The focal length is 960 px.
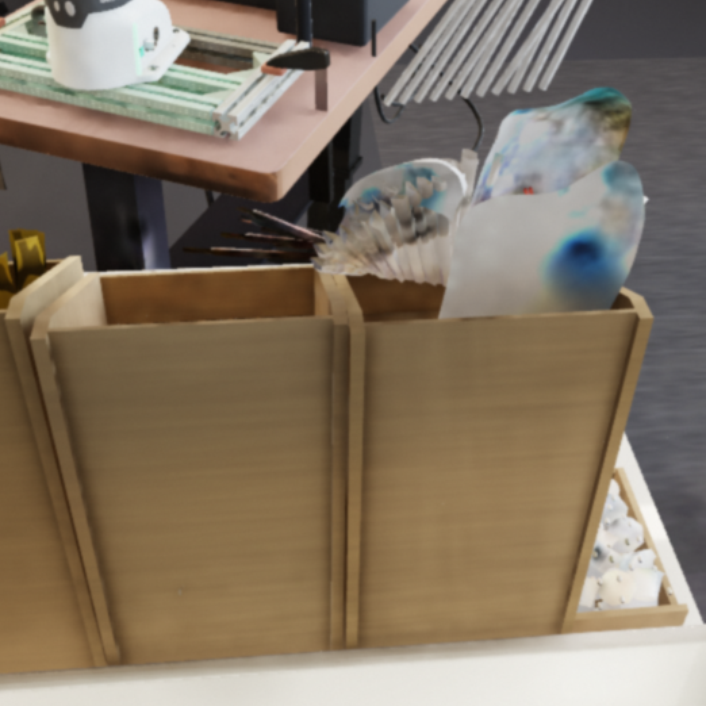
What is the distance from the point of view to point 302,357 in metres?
0.52

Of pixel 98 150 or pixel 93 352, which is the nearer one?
pixel 93 352

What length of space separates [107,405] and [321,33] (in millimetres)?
1154

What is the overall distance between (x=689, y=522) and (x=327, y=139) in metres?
1.15

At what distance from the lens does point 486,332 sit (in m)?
0.52

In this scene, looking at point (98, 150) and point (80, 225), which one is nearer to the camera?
point (98, 150)

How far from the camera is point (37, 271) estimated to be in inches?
25.53

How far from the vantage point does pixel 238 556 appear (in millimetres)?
625

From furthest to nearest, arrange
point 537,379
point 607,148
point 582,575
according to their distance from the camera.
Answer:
point 582,575 > point 607,148 > point 537,379

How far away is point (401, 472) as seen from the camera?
1.905ft

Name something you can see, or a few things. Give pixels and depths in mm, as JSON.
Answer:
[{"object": "wooden rack", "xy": [236, 361], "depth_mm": 520}]

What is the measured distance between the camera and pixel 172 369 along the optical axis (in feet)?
1.70

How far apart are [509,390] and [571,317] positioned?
58mm

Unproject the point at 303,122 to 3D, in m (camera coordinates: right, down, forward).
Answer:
(-0.071, -0.330, 1.359)

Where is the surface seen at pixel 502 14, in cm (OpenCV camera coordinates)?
(8.5, -19.2, 53.6)

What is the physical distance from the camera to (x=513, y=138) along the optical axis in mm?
578

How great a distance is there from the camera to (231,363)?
521 millimetres

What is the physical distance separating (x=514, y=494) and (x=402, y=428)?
0.10 meters
